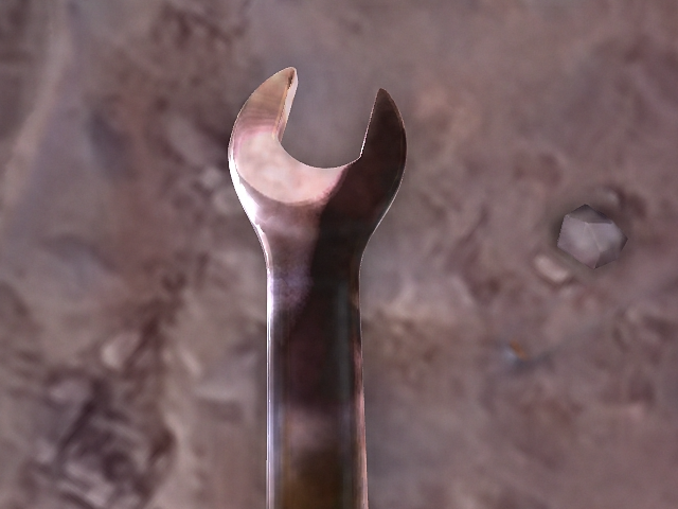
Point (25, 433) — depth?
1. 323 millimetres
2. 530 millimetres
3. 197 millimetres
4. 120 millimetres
4
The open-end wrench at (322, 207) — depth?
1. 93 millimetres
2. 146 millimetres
1
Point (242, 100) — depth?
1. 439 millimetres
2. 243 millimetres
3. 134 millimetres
3
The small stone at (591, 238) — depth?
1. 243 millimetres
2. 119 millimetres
2
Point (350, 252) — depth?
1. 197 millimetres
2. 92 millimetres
2
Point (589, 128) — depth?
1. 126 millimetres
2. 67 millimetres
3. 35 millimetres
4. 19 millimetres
1
